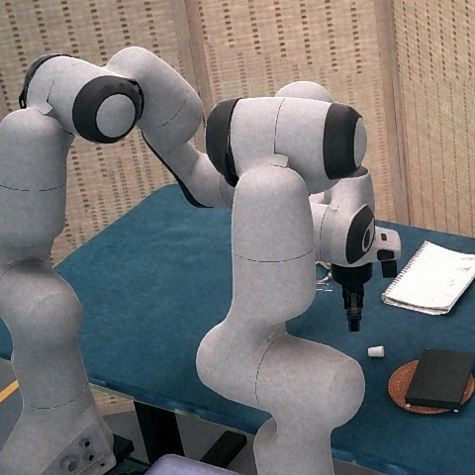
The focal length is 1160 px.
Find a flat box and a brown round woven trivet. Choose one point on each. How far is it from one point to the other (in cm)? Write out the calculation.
Flat box: at (425, 389), depth: about 206.5 cm
Brown round woven trivet: at (400, 385), depth: about 211.2 cm
Difference across the image: about 4.3 cm
Depth difference = 211.2 - 206.5 = 4.7 cm
Straight-line distance = sqrt(difference across the image^2 + depth difference^2) = sqrt(4.3^2 + 4.7^2) = 6.4 cm
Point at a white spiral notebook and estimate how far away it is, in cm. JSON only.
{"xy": [454, 273], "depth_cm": 240.7}
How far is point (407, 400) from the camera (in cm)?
205.5
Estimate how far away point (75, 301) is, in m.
1.794
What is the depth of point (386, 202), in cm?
313.3
